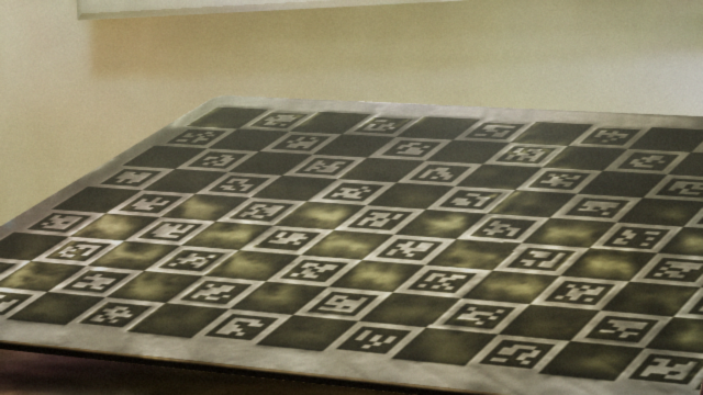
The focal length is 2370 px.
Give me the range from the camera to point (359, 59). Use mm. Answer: 1036 mm
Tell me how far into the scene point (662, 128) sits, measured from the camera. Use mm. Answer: 741 mm
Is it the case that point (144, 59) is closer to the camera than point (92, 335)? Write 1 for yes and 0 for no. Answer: 0
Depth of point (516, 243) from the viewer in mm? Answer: 663 mm
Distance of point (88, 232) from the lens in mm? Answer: 714 mm
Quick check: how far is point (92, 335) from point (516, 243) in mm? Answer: 121 mm
